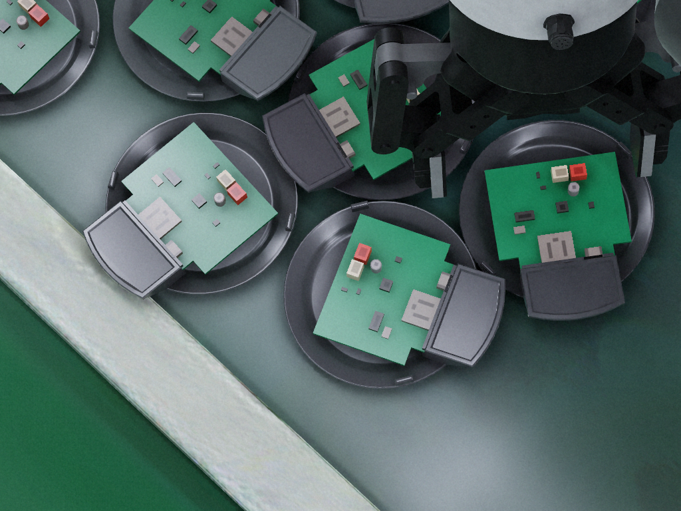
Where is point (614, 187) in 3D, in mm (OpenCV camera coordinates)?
(125, -31, 1009)

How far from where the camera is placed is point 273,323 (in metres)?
1.012

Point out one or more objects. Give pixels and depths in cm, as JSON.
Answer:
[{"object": "green circuit board module", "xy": [578, 181], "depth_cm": 101.1}]

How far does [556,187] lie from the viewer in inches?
39.78

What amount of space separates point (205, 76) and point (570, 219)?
0.611 ft

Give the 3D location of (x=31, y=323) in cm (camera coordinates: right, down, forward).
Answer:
(-14.2, 3.1, 102.2)

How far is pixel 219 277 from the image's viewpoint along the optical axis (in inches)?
39.94

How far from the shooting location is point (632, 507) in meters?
0.977

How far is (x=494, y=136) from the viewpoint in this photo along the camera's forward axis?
103.5cm

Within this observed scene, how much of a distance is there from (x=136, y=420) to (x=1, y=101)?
16.8 centimetres

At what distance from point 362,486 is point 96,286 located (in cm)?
15.3

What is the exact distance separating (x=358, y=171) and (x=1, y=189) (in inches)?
6.56

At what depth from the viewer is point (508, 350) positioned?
39.46 inches

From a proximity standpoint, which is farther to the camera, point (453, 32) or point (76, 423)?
point (76, 423)

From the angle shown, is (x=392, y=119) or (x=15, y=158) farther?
(x=15, y=158)

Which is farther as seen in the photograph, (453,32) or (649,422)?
(649,422)

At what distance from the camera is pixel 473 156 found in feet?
3.388

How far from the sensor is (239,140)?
3.400 ft
